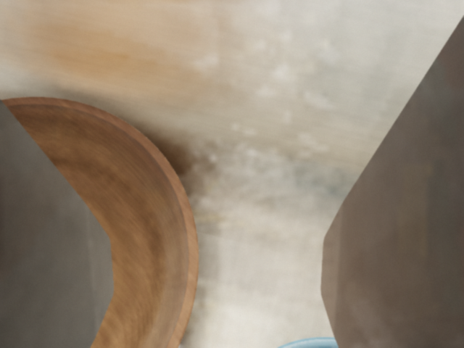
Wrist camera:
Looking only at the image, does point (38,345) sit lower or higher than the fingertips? lower
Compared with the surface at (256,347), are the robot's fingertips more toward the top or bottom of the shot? top
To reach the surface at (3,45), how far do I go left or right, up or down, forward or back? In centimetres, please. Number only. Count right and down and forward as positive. [-11.1, -2.8, +17.9]
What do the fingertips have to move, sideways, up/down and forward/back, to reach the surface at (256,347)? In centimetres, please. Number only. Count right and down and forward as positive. [+1.6, +13.0, +15.4]
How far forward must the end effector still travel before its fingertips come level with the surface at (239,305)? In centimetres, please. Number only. 16.8
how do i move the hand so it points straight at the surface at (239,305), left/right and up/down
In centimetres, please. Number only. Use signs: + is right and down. [+0.7, +11.2]
